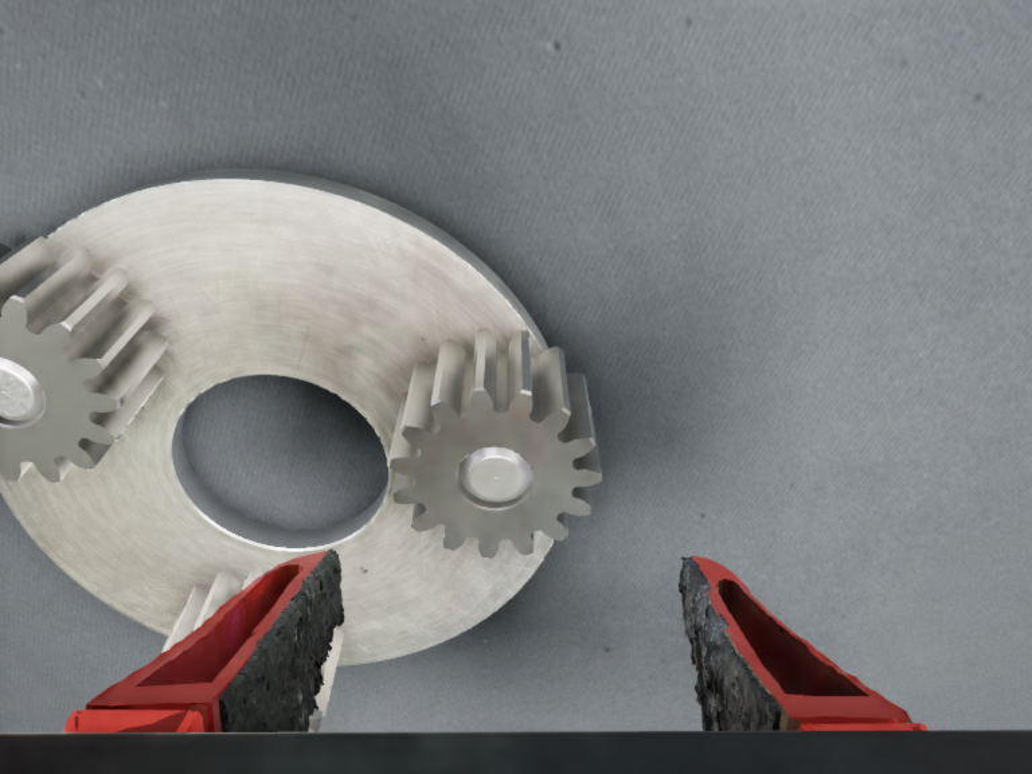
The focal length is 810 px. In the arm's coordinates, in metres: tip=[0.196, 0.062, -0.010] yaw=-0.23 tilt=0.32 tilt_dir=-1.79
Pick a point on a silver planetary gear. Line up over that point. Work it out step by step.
Silver planetary gear: pixel (79, 374)
Spot straight below the gripper: (510, 499)
Error right in the picture ~ -0.078 m
Error up in the picture ~ 0.030 m
Picture right, in the arm's axes = (cos(yaw), sin(yaw)) = (cos(-0.23), sin(-0.23)) = (0.974, -0.228)
Picture up, in the arm's axes = (-sin(yaw), cos(yaw)) = (0.228, 0.974)
Move = error right * picture right + error up * picture up = -0.078 * (0.974, -0.228) + 0.030 * (0.228, 0.974) = (-0.069, 0.047) m
Goal = tip + move = (0.196, 0.062) + (-0.069, 0.047) = (0.127, 0.109) m
Distance to move = sqrt((-0.069)**2 + 0.047**2) = 0.083 m
Lined up before the move (within 0.02 m)? 0.083 >= 0.02, so no
